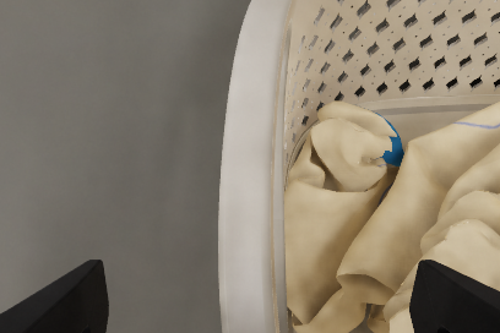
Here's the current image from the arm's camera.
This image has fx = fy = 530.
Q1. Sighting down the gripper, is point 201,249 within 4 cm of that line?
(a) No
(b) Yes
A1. a

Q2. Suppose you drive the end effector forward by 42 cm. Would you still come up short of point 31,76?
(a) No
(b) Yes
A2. a

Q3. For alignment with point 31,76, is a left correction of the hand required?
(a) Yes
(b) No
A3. a

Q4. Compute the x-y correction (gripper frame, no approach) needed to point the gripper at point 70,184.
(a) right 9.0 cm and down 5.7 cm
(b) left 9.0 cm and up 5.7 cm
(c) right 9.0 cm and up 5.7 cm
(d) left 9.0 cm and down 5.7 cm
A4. d

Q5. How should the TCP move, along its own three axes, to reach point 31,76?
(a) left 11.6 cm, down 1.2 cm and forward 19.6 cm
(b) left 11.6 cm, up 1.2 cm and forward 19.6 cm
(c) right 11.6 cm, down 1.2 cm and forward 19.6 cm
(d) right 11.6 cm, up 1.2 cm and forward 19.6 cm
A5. a

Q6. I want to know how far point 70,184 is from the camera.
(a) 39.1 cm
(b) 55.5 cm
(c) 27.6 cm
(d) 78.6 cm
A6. c

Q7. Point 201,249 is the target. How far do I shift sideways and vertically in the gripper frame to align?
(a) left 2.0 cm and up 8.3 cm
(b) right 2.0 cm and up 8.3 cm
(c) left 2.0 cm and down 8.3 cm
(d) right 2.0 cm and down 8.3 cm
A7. c

